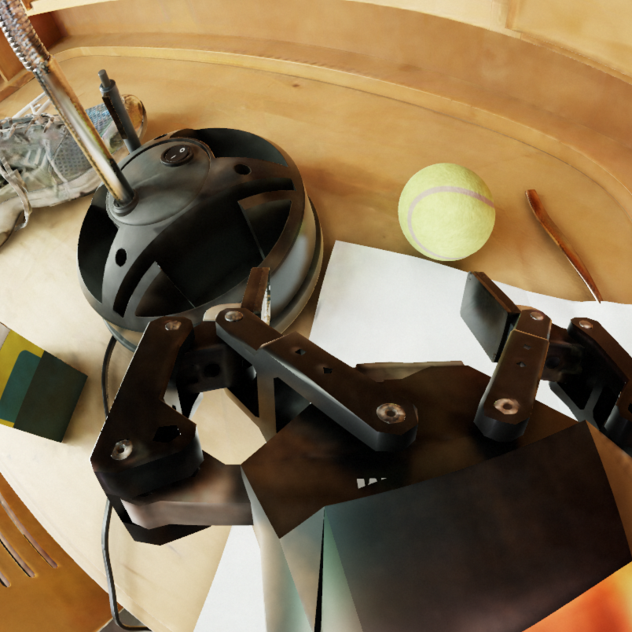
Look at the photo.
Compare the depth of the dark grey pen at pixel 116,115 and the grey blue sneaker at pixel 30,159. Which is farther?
grey blue sneaker
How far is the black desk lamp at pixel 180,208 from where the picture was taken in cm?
19.7
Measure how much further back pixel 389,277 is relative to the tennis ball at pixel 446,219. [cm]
3.6
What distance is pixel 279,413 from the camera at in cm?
10.1
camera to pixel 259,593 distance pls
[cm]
18.2
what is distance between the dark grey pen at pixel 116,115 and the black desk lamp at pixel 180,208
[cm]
6.8
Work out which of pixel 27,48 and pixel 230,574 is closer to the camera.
pixel 27,48
